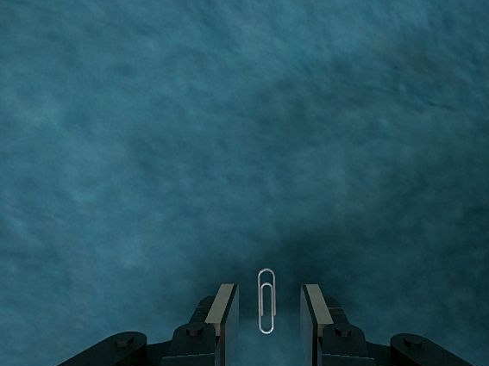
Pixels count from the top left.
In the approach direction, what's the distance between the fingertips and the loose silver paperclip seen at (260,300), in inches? 0.6
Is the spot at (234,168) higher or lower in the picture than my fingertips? higher
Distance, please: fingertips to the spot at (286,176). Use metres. 0.056
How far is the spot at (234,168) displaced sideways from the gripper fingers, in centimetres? 1.5 to the left
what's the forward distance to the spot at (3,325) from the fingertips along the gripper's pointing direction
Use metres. 0.015
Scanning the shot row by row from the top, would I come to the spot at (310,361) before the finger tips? no
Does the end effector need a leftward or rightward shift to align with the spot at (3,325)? left
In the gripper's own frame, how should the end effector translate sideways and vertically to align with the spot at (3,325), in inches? 4.6 to the left and 0.5 down
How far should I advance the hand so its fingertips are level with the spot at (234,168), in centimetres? 1.5
